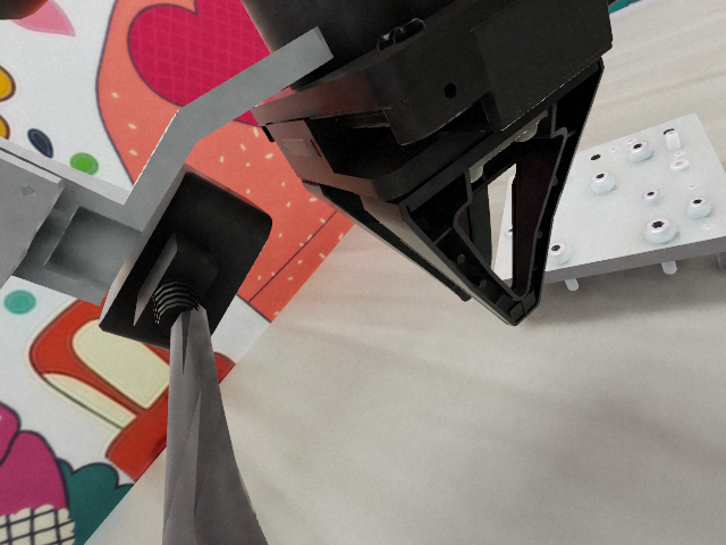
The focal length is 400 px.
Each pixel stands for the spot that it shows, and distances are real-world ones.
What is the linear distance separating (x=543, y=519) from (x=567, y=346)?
0.089 meters

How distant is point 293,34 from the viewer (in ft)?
0.291

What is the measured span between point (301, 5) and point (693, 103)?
0.352 metres

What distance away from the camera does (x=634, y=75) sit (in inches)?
14.95

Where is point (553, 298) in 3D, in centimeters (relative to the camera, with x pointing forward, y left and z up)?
(24.7, -11.9, -1.6)

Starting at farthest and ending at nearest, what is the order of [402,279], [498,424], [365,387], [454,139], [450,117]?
[402,279] > [365,387] > [498,424] > [454,139] > [450,117]

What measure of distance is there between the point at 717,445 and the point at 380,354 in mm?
197

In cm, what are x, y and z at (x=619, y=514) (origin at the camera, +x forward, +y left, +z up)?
(15.4, -10.0, -9.4)

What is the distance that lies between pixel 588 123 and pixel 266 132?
34.2cm

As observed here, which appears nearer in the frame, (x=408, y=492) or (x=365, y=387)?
(x=408, y=492)

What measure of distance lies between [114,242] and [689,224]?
0.737 feet

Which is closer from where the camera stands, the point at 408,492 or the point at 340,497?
the point at 408,492

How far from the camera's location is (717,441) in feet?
0.498

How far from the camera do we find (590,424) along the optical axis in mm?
183

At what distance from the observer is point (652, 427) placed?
168mm

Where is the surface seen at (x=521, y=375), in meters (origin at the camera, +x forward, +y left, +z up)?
(0.222, -0.089, -0.057)

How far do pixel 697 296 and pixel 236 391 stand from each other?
0.362 meters

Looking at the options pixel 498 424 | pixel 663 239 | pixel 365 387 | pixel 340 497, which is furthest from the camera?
pixel 365 387

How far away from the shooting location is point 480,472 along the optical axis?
0.197 metres

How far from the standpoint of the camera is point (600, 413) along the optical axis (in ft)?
0.603

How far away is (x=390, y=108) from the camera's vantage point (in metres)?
0.063

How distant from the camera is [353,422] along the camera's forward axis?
271 millimetres

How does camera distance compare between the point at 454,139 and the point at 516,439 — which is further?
the point at 516,439
